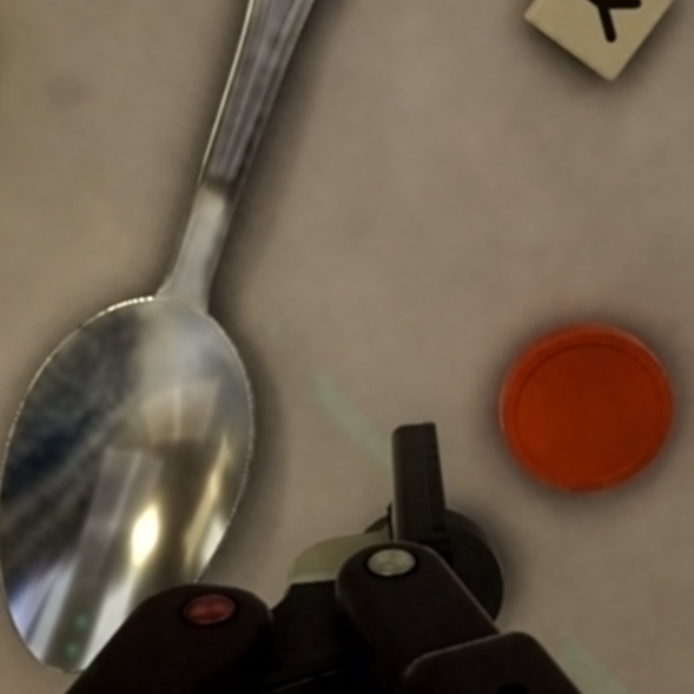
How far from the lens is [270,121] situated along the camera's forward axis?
203 millimetres

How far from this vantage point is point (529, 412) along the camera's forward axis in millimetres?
214

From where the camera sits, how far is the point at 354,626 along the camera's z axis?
11.5 centimetres

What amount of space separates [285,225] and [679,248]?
0.074m

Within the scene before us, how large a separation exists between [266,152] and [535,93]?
0.050 meters

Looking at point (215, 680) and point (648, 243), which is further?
point (648, 243)

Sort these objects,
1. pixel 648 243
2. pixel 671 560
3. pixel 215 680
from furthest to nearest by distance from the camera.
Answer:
pixel 671 560 > pixel 648 243 > pixel 215 680

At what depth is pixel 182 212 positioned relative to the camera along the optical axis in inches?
8.24

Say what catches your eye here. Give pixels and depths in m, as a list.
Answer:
- metal utensil (75,508): 0.220 m

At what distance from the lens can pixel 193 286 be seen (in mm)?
205

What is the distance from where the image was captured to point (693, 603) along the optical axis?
0.766 ft

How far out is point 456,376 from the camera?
8.60 inches

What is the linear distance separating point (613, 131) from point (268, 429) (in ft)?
0.284

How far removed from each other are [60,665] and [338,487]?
0.194ft

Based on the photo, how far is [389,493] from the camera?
22.7cm

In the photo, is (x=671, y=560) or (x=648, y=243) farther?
(x=671, y=560)

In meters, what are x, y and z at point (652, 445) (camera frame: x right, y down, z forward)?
(0.058, 0.019, 0.215)

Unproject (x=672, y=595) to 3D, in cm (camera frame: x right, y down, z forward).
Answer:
(6.7, 5.1, 23.3)
